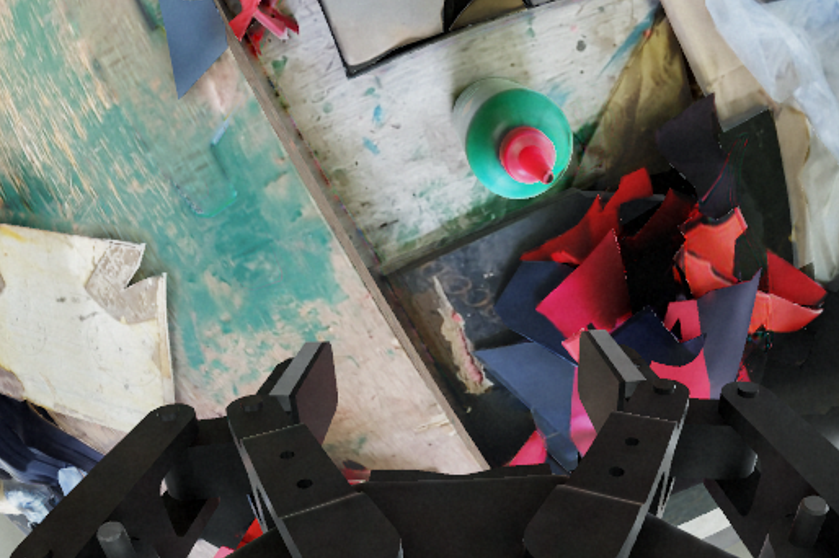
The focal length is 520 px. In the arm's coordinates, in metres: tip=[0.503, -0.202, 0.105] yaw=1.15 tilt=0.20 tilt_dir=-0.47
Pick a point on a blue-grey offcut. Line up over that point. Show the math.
Blue-grey offcut: at (195, 46)
Where the gripper would land: (452, 181)
Offset right in the image ≈ -0.133 m
Offset up in the image ≈ 0.101 m
Image right, in the arm's axes = (cos(yaw), sin(yaw)) = (cos(1.15), sin(1.15)) = (0.408, 0.913)
Image up, in the arm's axes = (-sin(yaw), cos(yaw)) = (-0.913, 0.408)
Move = offset right × image right + offset up × image up = -0.133 × (0.408, 0.913) + 0.101 × (-0.913, 0.408) = (-0.146, -0.080) m
New position = tip + move = (0.503, -0.202) + (-0.146, -0.080) = (0.357, -0.282) m
Distance to move = √((-0.146)² + (-0.080)²) = 0.166 m
Lined up already (within 0.02 m)? 0.166 ≥ 0.02, so no
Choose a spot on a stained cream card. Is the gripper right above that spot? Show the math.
Stained cream card: at (71, 361)
Where the gripper would land: (452, 181)
Offset right in the image ≈ -0.295 m
Offset up in the image ≈ -0.101 m
Image right, in the arm's axes = (cos(yaw), sin(yaw)) = (cos(1.15), sin(1.15)) = (0.408, 0.913)
Image up, in the arm's axes = (-sin(yaw), cos(yaw)) = (-0.913, 0.408)
Move = offset right × image right + offset up × image up = -0.295 × (0.408, 0.913) + (-0.101) × (-0.913, 0.408) = (-0.028, -0.311) m
New position = tip + move = (0.503, -0.202) + (-0.028, -0.311) = (0.475, -0.513) m
Distance to move = √((-0.028)² + (-0.311)²) = 0.312 m
Lined up (within 0.02 m)? 0.312 ≥ 0.02, so no
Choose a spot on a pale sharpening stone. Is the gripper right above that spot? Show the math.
Pale sharpening stone: at (369, 20)
Where the gripper would land: (452, 181)
Offset right in the image ≈ -0.041 m
Offset up in the image ≈ 0.104 m
Image right, in the arm's axes = (cos(yaw), sin(yaw)) = (cos(1.15), sin(1.15)) = (0.408, 0.913)
Image up, in the arm's axes = (-sin(yaw), cos(yaw)) = (-0.913, 0.408)
Move = offset right × image right + offset up × image up = -0.041 × (0.408, 0.913) + 0.104 × (-0.913, 0.408) = (-0.112, 0.005) m
New position = tip + move = (0.503, -0.202) + (-0.112, 0.005) = (0.391, -0.197) m
Distance to move = √((-0.112)² + 0.005²) = 0.112 m
Lined up (within 0.02 m)? 0.112 ≥ 0.02, so no
